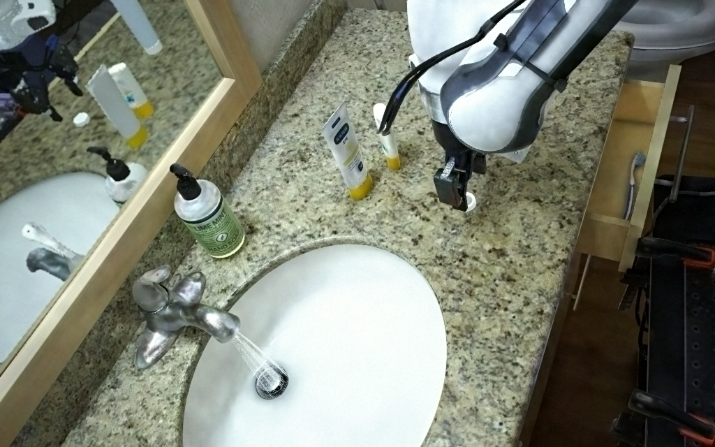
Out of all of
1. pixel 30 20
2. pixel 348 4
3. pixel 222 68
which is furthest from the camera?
pixel 348 4

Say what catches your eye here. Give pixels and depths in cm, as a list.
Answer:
- faucet handle (144, 288): 81.2 cm
- large white tube (351, 156): 89.4 cm
- tap (174, 321): 83.3 cm
- green soap bottle (221, 242): 90.6 cm
- blue toothbrush (631, 191): 103.1 cm

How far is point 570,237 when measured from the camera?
2.753 feet

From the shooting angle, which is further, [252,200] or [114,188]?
[252,200]

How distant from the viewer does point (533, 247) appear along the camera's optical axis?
2.757 feet

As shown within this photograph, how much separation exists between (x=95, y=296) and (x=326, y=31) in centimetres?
67.7

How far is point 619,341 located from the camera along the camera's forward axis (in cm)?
159.9

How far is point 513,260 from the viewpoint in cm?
83.6

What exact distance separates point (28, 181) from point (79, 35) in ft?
0.600

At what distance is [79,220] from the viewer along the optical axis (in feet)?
2.561

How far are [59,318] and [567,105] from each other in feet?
2.635

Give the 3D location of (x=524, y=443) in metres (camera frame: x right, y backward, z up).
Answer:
(0.354, -1.294, -0.466)

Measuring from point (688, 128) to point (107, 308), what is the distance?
3.092 feet

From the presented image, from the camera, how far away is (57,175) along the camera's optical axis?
73.7 cm

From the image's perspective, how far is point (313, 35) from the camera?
45.61 inches

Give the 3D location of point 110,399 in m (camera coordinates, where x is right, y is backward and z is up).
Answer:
(-0.341, -0.843, -0.244)

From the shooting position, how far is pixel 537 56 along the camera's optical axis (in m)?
0.489

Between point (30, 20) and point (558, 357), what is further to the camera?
point (558, 357)
